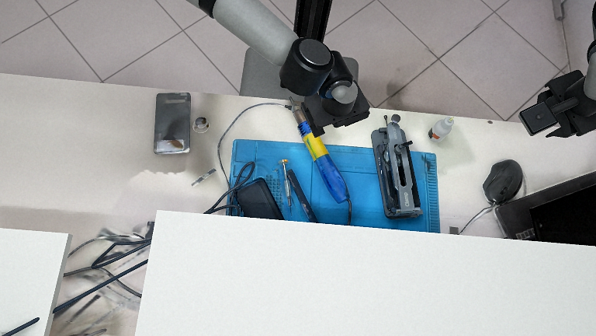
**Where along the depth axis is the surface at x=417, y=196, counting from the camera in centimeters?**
Maybe 89.1 centimetres.

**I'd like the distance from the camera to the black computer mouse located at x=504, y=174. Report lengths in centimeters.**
About 90.9 centimetres from the camera.

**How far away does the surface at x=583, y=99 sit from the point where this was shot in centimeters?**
Close to 65.0 centimetres.

